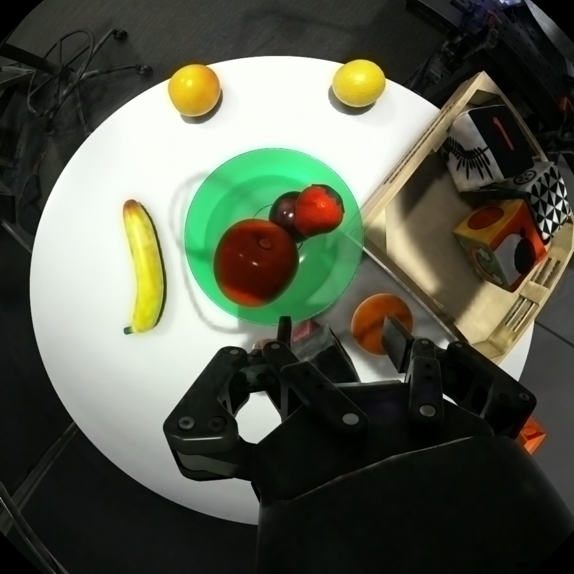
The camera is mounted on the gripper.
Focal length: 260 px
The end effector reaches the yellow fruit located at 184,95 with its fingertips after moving 0.138 m left, 0.201 m up and 0.087 m forward.
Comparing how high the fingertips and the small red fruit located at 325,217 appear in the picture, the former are lower.
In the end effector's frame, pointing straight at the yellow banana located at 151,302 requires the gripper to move down.
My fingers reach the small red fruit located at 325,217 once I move 0.004 m left, 0.069 m up and 0.052 m forward.
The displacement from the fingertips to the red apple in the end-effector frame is 0.060 m left, 0.038 m up and 0.033 m forward.
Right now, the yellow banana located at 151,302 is 0.227 m from the gripper tips.
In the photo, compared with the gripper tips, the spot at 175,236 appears higher.
